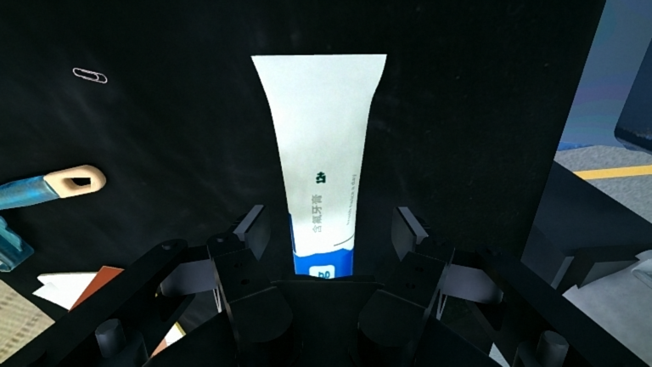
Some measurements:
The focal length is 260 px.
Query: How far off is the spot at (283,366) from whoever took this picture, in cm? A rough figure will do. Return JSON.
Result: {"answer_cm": 5}
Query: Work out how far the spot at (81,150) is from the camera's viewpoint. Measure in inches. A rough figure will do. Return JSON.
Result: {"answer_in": 10}
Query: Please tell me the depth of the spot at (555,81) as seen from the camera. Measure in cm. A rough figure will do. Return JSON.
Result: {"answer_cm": 21}
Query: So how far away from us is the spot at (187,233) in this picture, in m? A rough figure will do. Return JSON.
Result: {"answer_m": 0.31}
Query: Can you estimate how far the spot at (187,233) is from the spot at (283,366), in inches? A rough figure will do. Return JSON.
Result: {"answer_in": 12}
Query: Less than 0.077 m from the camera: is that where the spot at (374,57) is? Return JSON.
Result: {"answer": false}
